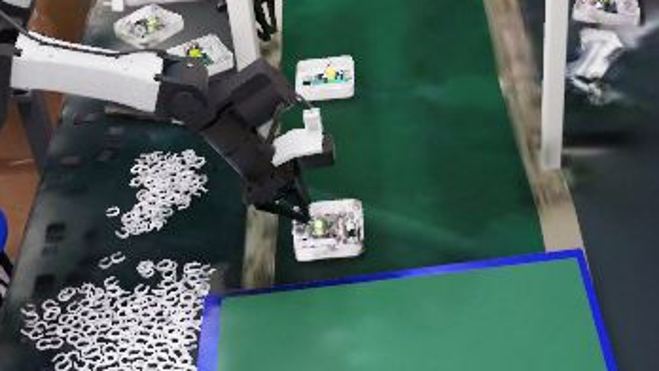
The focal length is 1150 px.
Looking at this photo, what's the depth of point (536, 301)? Report lengths in cm. No need to be exact.
Answer: 149 centimetres
Tell me the distance from the viewpoint to point (525, 10). Report lengths in cm. No need to be exact.
Answer: 210 centimetres
From where the camera stands, is the white housing at pixel (156, 21) or point (461, 307) closer?
Answer: point (461, 307)
which one is more distant the green board at pixel (493, 354) or point (502, 139)
Answer: point (502, 139)
What's the camera depth reading for point (606, 364)? Report lengths in cm. No need to be exact.
Answer: 140 centimetres
Guess how far point (521, 176) is from the lens. Report lengths in cm. No need to be exact.
Answer: 173 centimetres
